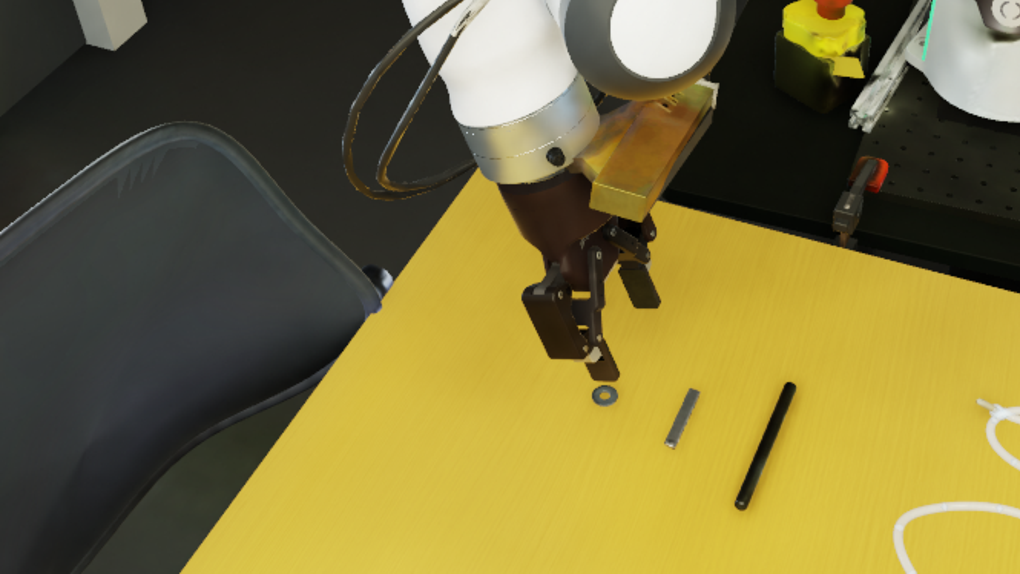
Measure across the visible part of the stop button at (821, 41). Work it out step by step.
Physical span ≈ 8.7 cm
Endpoints: (776, 37), (869, 47)
Span in the image = √((869 - 776)² + (47 - 37)²) = 94 px
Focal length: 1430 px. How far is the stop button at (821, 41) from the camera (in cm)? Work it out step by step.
Depth = focal length · physical span / span in the image = 1430 · 8.7 / 94 = 132.4 cm
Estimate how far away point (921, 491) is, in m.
1.031
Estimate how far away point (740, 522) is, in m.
1.017
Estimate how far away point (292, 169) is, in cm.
285.6
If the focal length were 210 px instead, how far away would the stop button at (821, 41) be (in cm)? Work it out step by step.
Depth = focal length · physical span / span in the image = 210 · 8.7 / 94 = 19.4 cm
